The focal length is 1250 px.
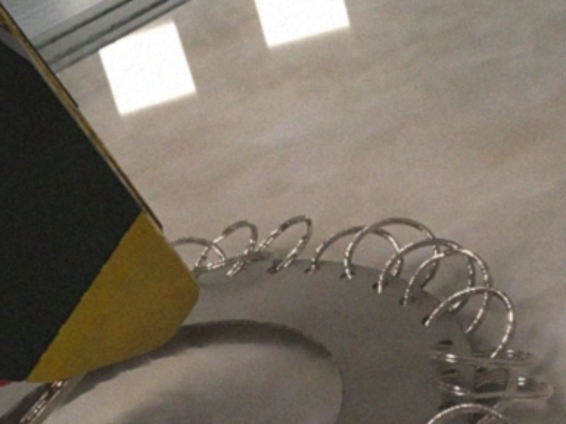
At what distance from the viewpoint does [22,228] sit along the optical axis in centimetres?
20.1

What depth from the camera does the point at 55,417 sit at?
0.290 m

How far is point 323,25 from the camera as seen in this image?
51.2 cm

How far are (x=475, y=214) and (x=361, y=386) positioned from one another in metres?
0.084

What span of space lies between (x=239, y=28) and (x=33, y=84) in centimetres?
35.5

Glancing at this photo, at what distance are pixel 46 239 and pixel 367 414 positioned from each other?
0.077 m

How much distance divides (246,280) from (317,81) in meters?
0.156

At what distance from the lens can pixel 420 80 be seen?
0.423m

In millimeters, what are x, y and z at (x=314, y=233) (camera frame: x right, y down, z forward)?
(9, 6, 340)

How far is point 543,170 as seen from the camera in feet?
1.099

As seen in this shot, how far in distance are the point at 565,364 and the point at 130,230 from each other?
0.097 m

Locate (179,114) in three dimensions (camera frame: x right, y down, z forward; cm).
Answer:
(-3.8, -3.6, 46.3)

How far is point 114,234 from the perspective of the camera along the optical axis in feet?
0.679

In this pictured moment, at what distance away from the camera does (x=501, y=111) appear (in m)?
0.379

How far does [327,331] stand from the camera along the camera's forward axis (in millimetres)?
277

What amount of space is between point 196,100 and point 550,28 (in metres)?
0.132

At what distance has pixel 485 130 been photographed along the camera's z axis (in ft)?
1.213

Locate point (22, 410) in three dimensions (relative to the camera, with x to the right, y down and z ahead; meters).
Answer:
(-0.062, 0.047, 0.298)
